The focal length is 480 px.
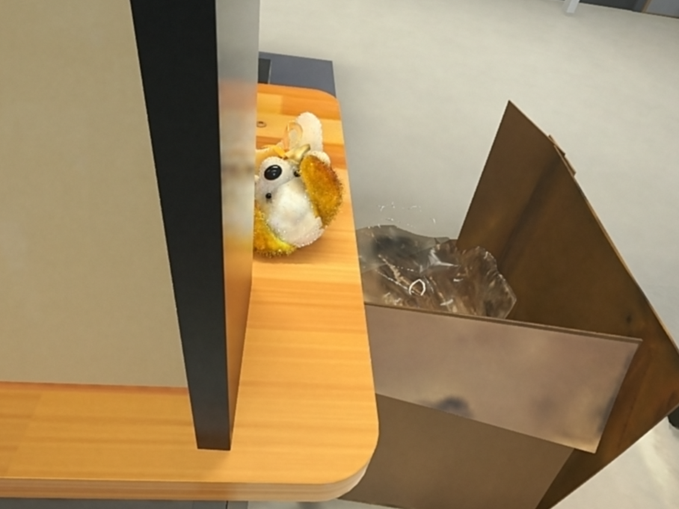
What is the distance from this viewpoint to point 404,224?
1192 millimetres

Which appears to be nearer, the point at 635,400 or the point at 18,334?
the point at 18,334

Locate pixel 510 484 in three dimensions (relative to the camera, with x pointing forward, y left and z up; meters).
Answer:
(0.660, -0.231, -0.311)

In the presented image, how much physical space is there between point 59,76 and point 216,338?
6.0cm

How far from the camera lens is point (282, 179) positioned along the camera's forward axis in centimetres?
20.8

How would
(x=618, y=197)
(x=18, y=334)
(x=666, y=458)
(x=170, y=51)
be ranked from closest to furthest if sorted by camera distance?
(x=170, y=51) → (x=18, y=334) → (x=666, y=458) → (x=618, y=197)

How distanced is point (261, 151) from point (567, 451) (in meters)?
0.59

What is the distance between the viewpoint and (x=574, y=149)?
1654mm

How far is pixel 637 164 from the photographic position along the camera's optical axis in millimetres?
1640

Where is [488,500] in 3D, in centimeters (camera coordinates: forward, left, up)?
(68.1, -20.8, -34.4)

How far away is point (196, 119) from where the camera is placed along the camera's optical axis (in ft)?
0.22

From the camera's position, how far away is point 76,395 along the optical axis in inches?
6.10

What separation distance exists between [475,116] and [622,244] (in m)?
0.70

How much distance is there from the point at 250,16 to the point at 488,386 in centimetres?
49.7

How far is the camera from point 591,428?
0.54 metres

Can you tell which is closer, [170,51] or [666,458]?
[170,51]

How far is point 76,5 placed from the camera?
7.7cm
